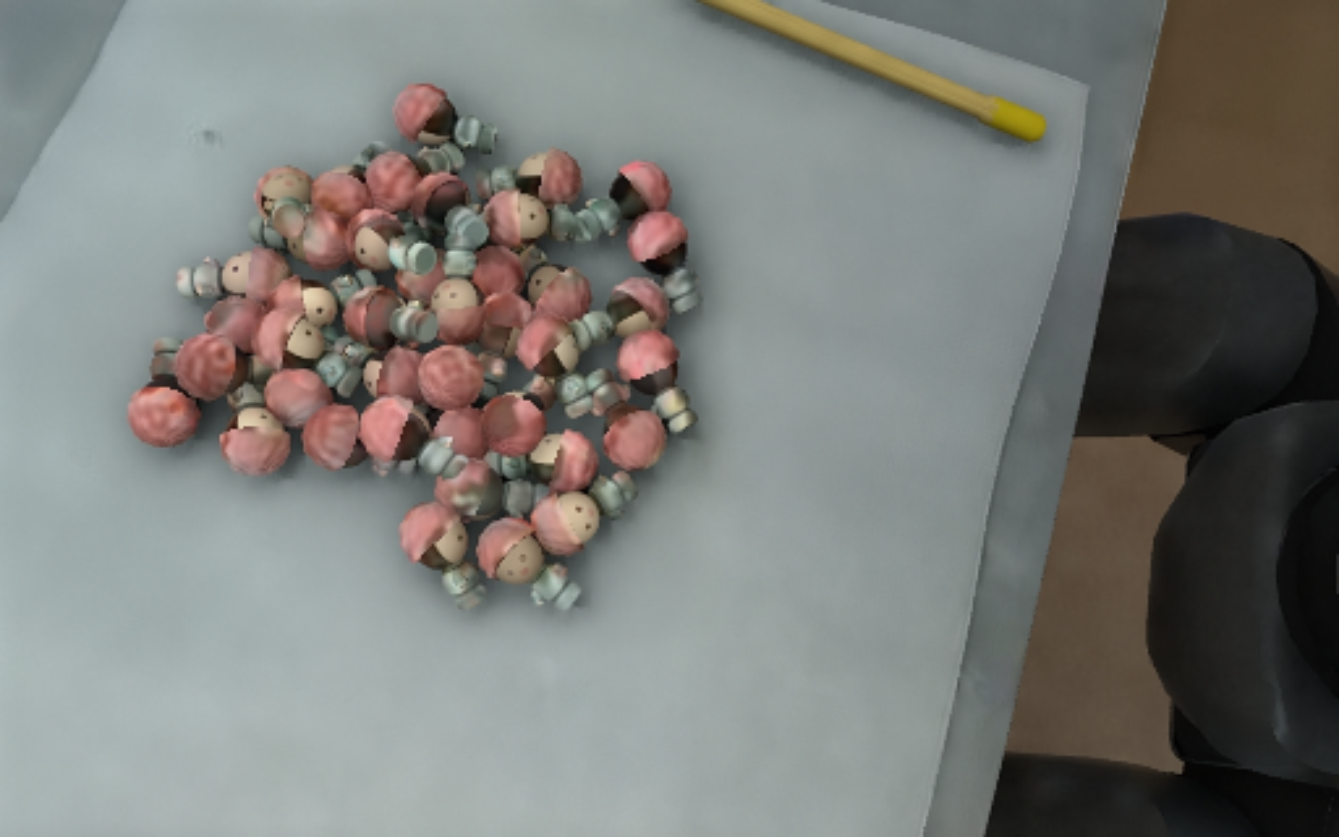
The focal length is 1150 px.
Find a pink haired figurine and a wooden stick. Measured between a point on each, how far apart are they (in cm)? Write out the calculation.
Pink haired figurine: at (411, 435), depth ≈ 32.7 cm
Wooden stick: at (987, 113), depth ≈ 38.8 cm
Difference across the image ≈ 21.0 cm
Depth difference = 38.8 - 32.7 = 6.1 cm
Straight-line distance = sqrt(difference across the image^2 + depth difference^2) = sqrt(21.0^2 + 6.1^2) = 21.9 cm
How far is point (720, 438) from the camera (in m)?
0.36
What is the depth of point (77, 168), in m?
0.36
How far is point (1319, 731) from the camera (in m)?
0.37
